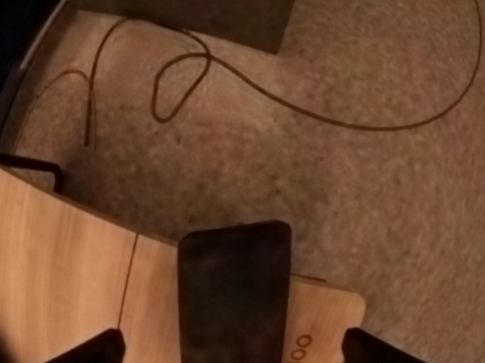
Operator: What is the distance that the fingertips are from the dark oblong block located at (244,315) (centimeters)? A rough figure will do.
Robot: 3 cm
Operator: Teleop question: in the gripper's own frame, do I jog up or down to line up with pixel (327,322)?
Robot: down
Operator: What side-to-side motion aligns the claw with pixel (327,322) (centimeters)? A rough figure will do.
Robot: 6 cm to the right
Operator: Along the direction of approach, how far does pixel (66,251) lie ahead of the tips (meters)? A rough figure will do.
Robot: 0.05 m
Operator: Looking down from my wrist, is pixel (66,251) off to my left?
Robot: yes
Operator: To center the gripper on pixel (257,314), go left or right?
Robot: right
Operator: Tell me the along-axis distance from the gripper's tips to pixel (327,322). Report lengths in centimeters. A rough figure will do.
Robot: 5 cm
